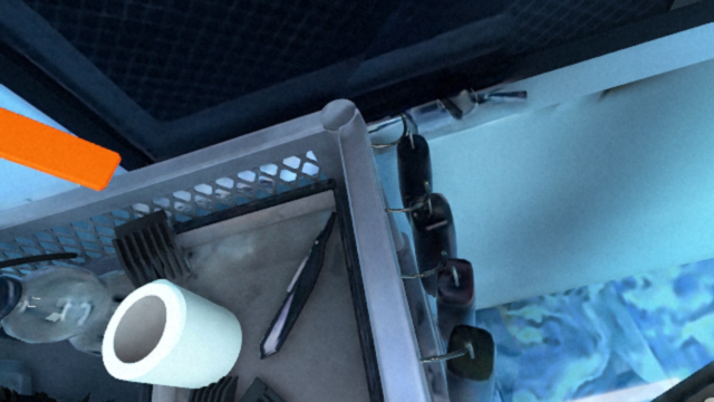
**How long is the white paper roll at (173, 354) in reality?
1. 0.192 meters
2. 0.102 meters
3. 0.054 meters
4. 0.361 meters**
2

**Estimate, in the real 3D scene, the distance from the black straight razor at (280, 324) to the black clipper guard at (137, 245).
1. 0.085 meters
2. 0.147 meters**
2

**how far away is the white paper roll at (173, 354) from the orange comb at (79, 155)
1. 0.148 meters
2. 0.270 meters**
1

